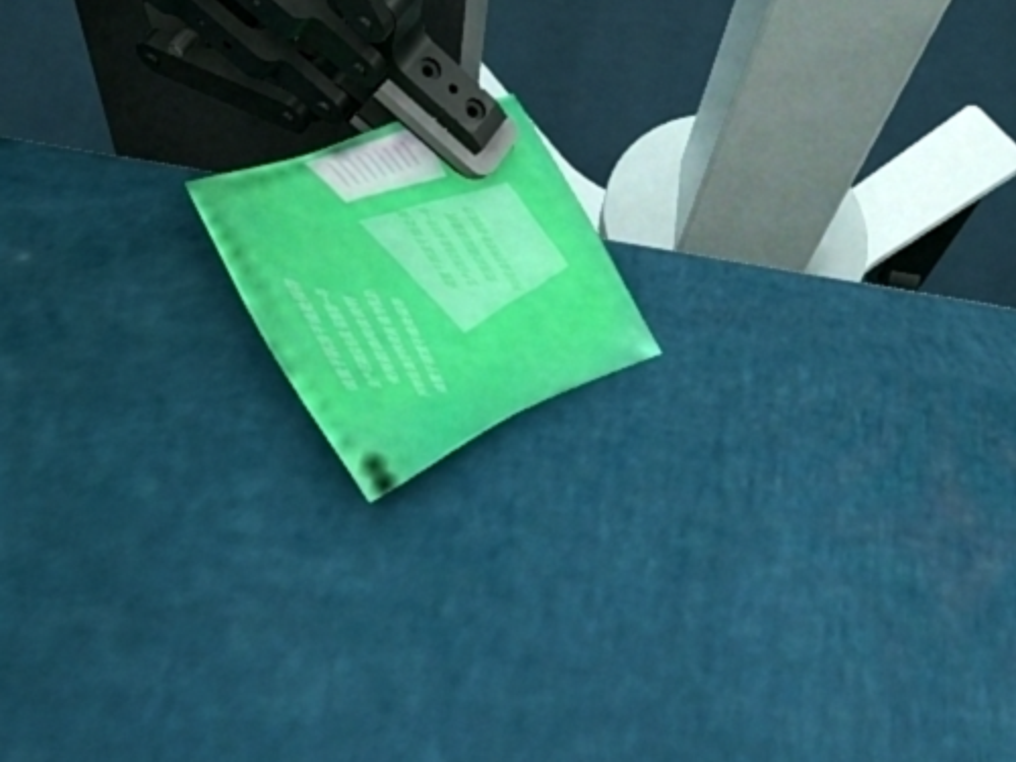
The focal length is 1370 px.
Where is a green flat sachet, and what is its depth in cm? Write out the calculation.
Position in the image: (435, 265)
Opposite edges: (355, 137), (500, 420)
Apparent size = sqrt((500 - 355)**2 + (420 - 137)**2) = 318 px
Actual size ~ 9.0 cm
Depth = focal length * actual size / apparent size = 1370 * 9.0 / 318 = 38.8 cm
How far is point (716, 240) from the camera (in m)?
0.80
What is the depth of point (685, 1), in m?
1.44
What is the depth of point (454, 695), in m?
0.33
